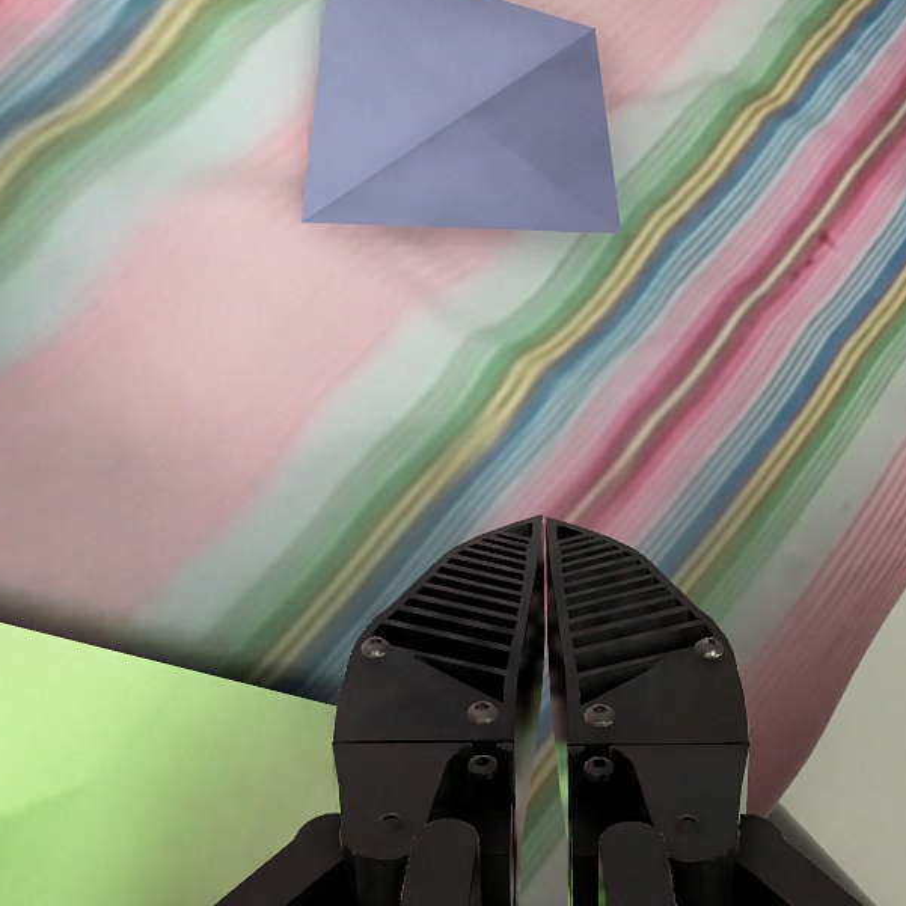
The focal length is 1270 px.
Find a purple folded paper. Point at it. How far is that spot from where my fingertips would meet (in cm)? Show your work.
Where the fingertips would meet: at (545, 591), depth ≈ 21.5 cm
Purple folded paper: at (403, 148), depth ≈ 29.1 cm
Ahead = object depth - fingertip depth = 29.1 - 21.5 = 7.6 cm
Right of the fingertips ≈ -3.3 cm
Down from the fingertips ≈ -8.6 cm
Total distance = √(ahead² + right² + down²) = √(7.6² + (-3.3)² + (-8.6)²) = 11.9 cm
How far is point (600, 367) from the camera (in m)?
0.305
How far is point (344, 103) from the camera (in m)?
0.287
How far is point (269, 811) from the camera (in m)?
0.239
